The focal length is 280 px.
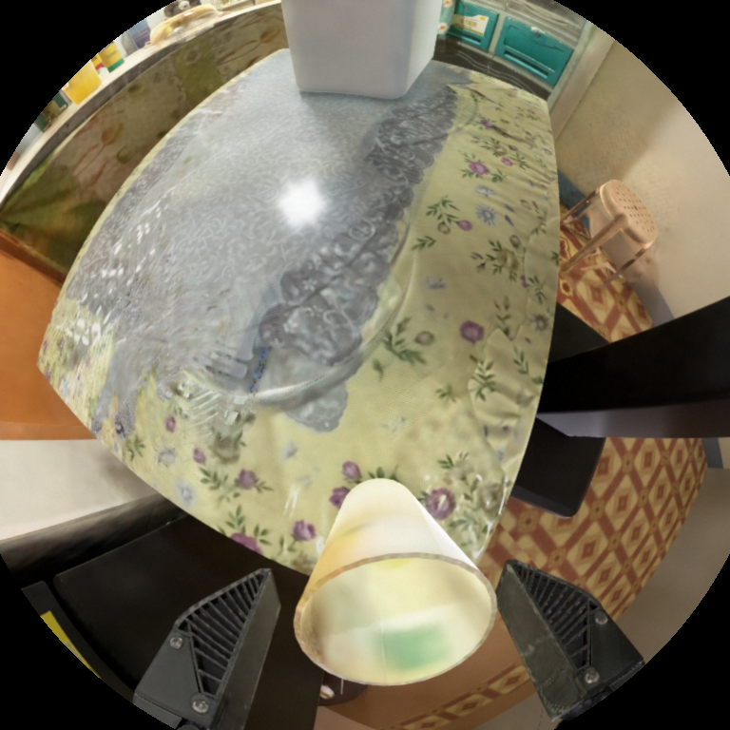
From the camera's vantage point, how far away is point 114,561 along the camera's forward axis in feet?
0.832

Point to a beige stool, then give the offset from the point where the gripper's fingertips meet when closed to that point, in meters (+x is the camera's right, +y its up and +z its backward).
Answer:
(637,221), offset (0.967, 0.603, -0.474)

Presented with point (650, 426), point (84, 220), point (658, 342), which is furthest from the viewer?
point (84, 220)

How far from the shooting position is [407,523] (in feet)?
0.309

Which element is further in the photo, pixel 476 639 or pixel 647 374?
pixel 647 374

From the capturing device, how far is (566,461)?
0.607m

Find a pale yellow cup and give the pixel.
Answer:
(384, 613)

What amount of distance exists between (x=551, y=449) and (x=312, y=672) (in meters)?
0.819

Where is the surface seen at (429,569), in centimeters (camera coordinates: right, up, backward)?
(3.5, -11.1, -12.3)

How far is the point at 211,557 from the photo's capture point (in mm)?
477

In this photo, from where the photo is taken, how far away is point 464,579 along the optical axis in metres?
0.088

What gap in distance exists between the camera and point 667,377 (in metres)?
0.238

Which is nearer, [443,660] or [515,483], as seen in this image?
[443,660]

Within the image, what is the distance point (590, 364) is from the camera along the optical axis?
1.487ft

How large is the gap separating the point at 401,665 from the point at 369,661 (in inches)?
0.51

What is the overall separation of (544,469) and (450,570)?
68.4cm

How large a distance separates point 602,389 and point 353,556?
54.2 cm

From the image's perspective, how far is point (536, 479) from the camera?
1.972 ft

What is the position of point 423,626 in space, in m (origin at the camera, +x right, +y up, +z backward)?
(0.026, -0.117, -0.086)
